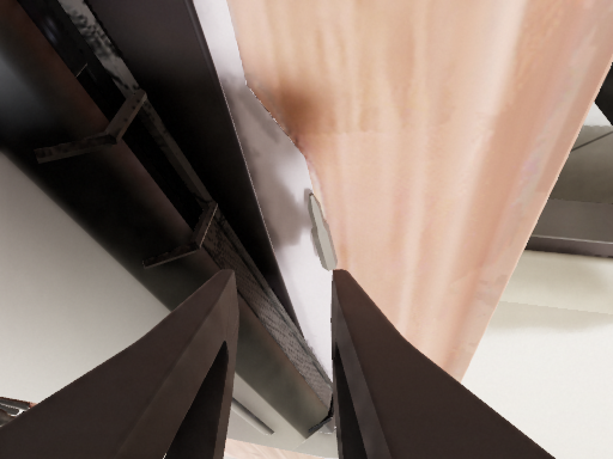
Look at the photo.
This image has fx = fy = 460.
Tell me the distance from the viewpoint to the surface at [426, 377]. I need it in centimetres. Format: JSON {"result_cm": 5.3}
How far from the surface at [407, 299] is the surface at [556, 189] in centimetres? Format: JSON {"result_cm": 122.0}
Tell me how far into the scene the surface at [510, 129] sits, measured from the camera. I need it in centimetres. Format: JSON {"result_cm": 7.8}
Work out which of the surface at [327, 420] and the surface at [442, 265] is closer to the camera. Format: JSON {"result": "surface at [442, 265]"}
